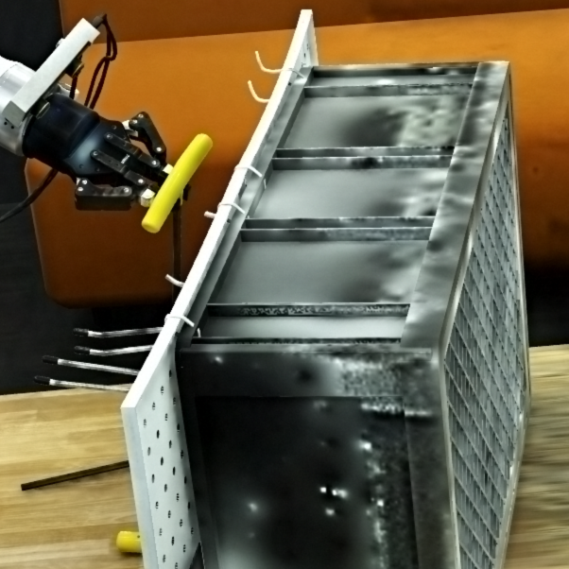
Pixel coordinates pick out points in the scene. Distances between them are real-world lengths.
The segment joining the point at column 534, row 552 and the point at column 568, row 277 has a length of 6.9 feet.
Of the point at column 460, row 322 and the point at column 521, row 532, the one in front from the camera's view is the point at column 460, row 322.
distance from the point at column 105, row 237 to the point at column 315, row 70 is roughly 5.9 feet
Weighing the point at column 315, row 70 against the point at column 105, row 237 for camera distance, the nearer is the point at column 315, row 70.
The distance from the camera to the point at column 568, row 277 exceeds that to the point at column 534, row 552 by 6.7 feet.
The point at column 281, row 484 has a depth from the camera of 6.0 feet.
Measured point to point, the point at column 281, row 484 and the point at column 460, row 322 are 0.7 feet apart.
